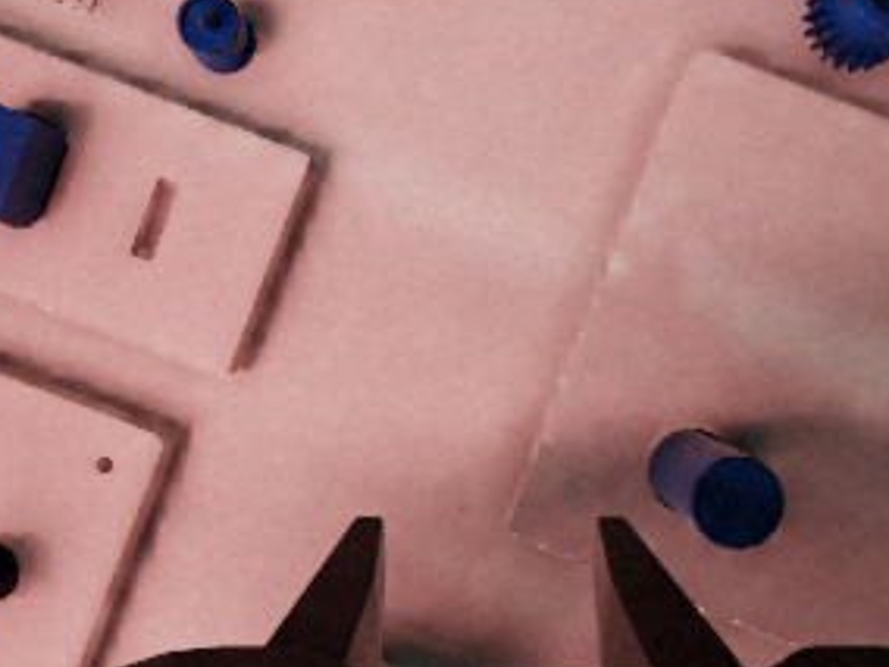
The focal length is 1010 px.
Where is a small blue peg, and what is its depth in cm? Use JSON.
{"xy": [214, 26], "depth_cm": 20.3}
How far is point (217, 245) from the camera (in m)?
0.21
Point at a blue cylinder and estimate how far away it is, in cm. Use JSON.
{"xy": [749, 505], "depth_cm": 16.9}
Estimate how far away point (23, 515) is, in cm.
21.0
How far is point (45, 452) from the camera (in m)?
0.21
